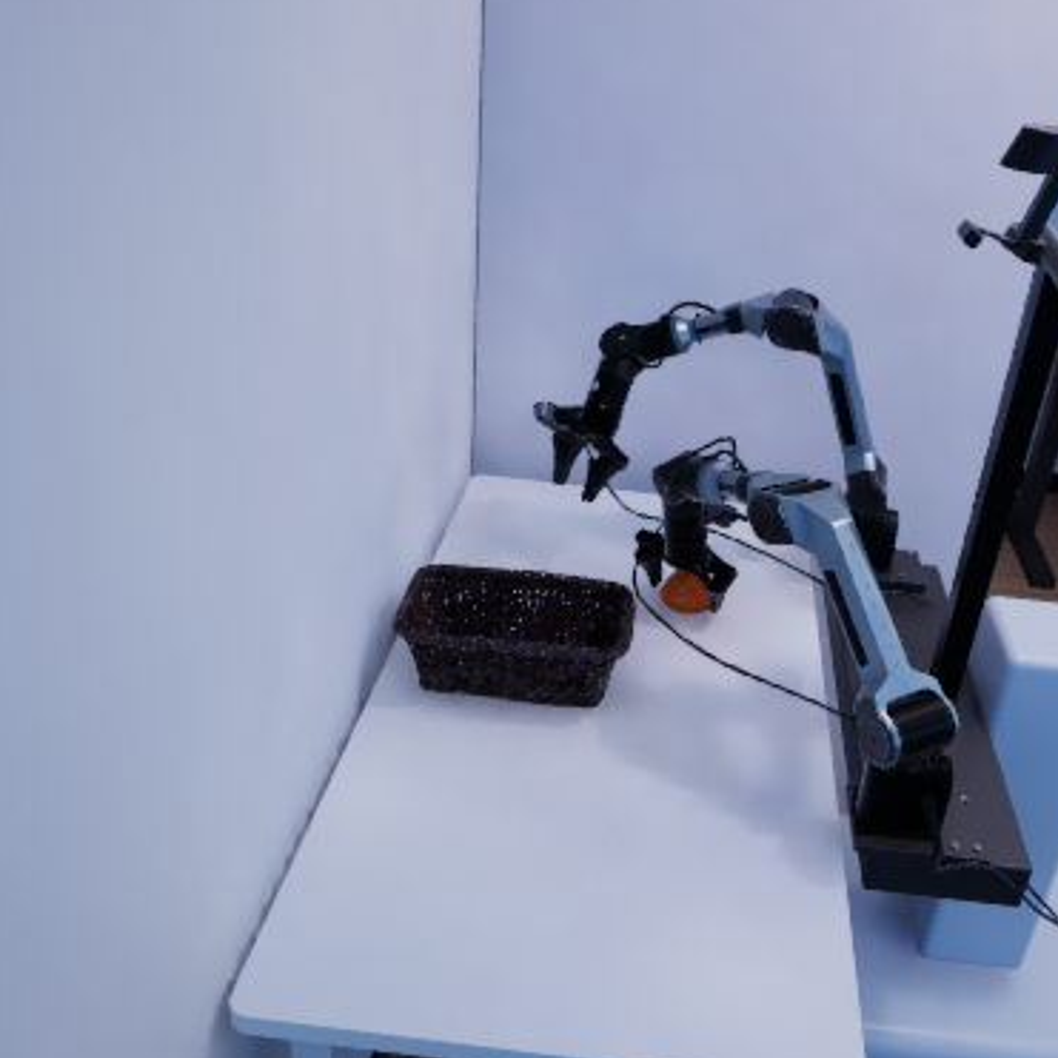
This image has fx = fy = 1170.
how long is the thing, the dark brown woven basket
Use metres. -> About 0.30 m
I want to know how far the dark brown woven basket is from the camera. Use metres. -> About 1.46 m
